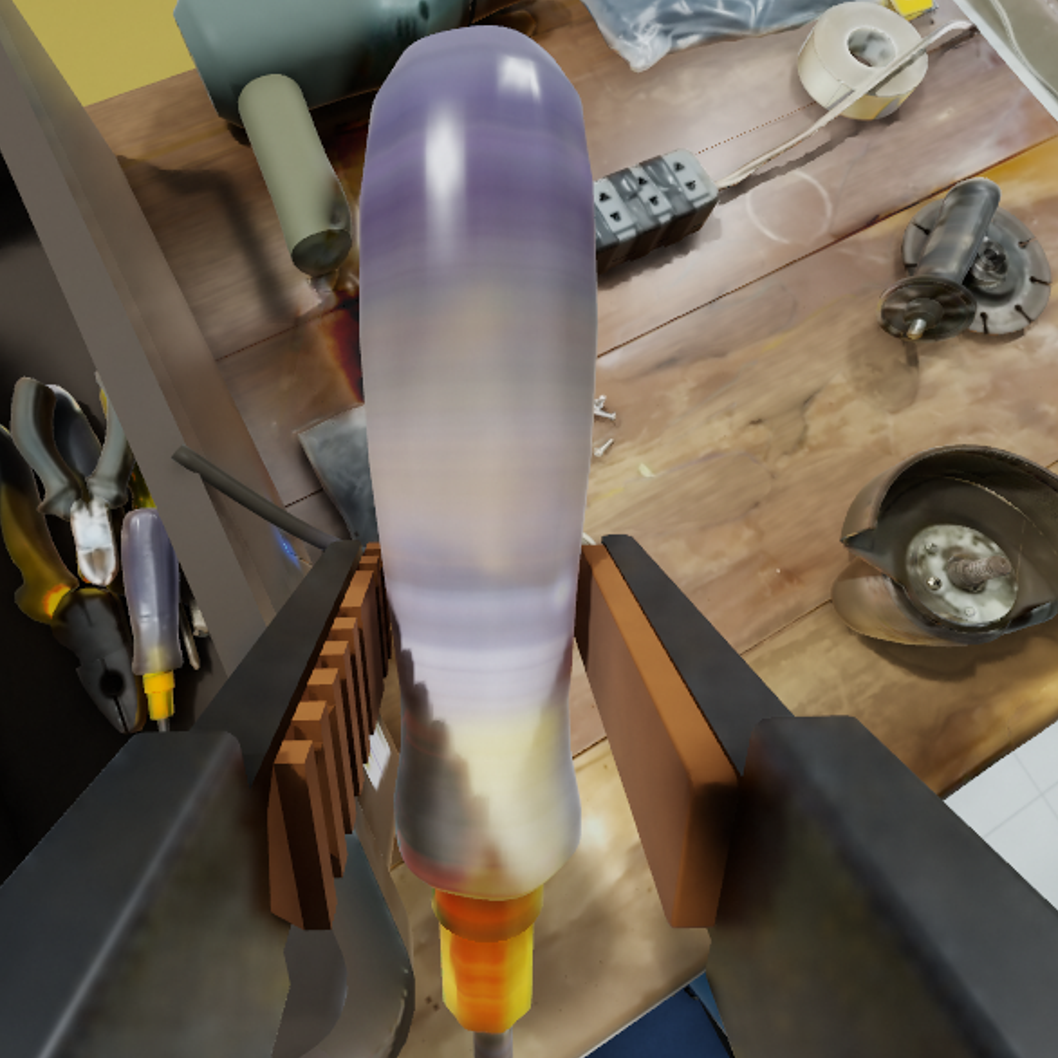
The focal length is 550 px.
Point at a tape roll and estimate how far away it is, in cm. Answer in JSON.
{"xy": [838, 65], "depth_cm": 41.5}
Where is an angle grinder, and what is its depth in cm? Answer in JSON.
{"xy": [995, 553], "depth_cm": 28.2}
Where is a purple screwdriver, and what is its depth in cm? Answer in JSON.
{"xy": [152, 556], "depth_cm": 28.9}
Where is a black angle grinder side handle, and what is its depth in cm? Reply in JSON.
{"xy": [937, 269], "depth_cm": 36.1}
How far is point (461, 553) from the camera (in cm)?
5.4
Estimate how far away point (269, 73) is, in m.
0.352
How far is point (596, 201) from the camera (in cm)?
36.6
